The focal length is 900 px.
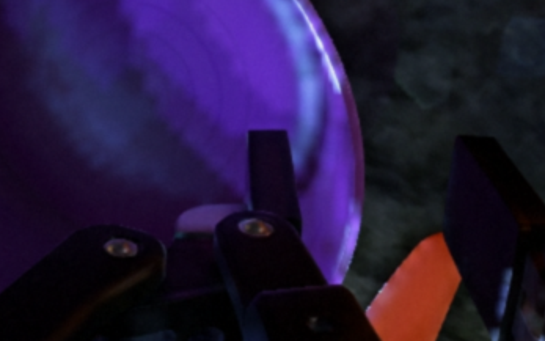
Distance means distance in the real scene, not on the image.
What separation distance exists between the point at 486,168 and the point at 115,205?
0.108 m

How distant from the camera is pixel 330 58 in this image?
156 mm

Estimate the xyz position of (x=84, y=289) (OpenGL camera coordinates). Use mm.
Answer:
(-23, -14, -108)

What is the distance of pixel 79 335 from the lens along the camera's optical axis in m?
0.104

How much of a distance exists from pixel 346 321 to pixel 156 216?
5.40 inches

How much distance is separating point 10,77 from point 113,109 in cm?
2.8

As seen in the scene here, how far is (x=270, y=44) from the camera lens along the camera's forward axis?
0.674 ft

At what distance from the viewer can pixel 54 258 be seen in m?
0.114

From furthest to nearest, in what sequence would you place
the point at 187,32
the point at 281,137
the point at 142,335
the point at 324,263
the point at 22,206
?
the point at 22,206
the point at 187,32
the point at 324,263
the point at 281,137
the point at 142,335

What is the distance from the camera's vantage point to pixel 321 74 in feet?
0.662

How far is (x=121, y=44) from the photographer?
0.696 ft

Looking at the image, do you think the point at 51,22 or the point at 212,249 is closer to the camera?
the point at 212,249

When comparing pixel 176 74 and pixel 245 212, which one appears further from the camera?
pixel 176 74

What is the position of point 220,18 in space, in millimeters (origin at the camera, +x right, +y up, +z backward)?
(-12, 35, -205)

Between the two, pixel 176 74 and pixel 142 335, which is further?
pixel 176 74

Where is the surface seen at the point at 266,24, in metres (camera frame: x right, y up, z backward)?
(-0.001, 0.033, -0.204)

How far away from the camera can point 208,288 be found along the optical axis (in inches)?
4.74

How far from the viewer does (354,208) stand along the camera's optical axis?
6.55 inches

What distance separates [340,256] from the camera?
0.173 m

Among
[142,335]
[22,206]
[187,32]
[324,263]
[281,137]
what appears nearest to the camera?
[142,335]
